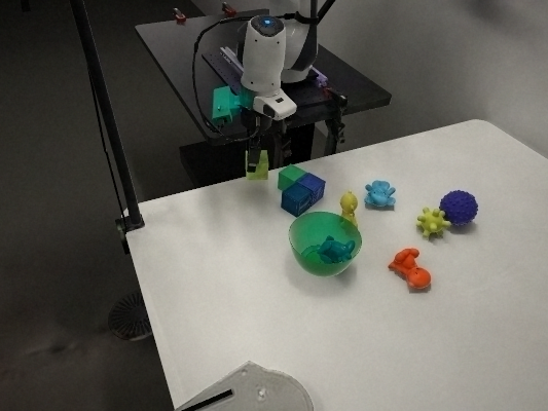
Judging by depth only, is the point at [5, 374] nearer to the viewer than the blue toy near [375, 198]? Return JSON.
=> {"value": false}
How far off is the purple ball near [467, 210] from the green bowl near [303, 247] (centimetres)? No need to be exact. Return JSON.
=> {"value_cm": 39}
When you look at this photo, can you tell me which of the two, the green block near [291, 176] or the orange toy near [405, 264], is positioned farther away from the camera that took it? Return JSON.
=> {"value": "green block"}
